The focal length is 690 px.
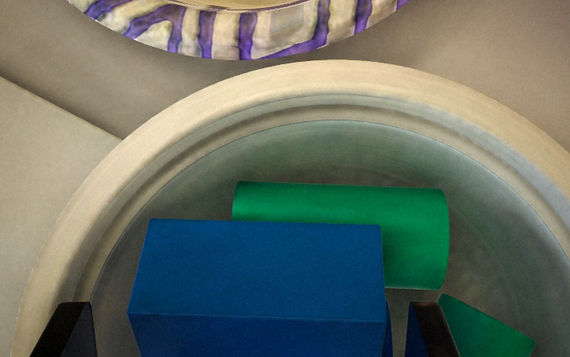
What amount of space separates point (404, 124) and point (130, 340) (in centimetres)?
10.1

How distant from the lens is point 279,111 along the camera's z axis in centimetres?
17.6

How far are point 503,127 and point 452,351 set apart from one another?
0.06 metres

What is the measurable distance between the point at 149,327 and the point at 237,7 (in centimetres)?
10.7

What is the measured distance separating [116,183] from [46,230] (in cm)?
6.4

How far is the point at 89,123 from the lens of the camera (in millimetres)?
221

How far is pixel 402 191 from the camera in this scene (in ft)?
0.64

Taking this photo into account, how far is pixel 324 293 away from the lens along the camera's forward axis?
0.522 ft

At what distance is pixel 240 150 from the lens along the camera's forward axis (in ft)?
0.61

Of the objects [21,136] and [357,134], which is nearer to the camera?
[357,134]

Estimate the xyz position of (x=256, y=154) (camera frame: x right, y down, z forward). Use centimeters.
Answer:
(-0.8, -0.7, 19.3)

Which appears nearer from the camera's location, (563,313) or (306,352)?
(306,352)

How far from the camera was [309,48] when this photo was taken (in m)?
0.19

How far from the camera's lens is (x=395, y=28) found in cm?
23.0

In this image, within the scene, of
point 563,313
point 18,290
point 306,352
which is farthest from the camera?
point 18,290

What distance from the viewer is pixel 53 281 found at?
0.17 metres

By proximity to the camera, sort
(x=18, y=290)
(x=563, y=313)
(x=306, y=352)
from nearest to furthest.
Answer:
1. (x=306, y=352)
2. (x=563, y=313)
3. (x=18, y=290)

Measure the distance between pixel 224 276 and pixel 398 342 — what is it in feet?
0.25

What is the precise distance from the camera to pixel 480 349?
184 mm

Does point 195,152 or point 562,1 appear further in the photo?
point 562,1

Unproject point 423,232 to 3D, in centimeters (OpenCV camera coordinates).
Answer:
(3.7, 1.4, 18.7)

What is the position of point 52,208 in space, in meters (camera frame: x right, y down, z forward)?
(-0.074, 0.009, 0.219)

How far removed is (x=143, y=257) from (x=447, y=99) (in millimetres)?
83
